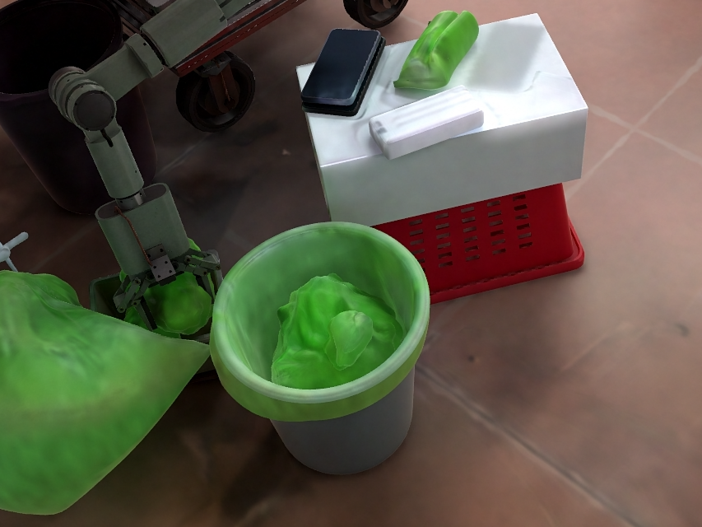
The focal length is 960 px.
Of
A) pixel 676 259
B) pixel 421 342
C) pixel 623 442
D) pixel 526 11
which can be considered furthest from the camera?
pixel 526 11

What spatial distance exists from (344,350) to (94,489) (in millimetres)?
473

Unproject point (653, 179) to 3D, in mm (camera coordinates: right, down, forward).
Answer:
(501, -139, 1586)

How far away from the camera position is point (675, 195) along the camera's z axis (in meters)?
1.560

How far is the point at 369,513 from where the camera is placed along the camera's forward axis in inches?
50.80

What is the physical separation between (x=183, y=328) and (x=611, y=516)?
2.056ft

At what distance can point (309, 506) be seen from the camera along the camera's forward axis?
1.308m

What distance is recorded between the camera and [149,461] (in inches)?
54.36

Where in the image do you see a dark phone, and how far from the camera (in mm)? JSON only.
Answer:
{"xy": [355, 52], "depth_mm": 1331}

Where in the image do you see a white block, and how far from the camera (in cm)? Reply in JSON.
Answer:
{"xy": [419, 123], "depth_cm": 120.9}

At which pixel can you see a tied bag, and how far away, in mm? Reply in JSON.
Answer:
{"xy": [55, 426], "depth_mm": 1155}

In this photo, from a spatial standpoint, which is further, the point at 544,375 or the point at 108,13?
the point at 108,13

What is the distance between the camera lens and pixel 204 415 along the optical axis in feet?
4.647

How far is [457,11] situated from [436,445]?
0.960 metres

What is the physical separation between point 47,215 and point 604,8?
1.124 m

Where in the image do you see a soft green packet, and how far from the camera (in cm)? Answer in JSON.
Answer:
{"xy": [450, 33], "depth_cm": 128.5}

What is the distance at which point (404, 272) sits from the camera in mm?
1200

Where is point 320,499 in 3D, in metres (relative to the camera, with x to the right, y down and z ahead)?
(-0.042, 0.322, 1.312)

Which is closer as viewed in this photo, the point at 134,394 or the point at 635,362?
the point at 134,394

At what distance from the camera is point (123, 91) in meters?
1.216

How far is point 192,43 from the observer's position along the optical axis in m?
1.211
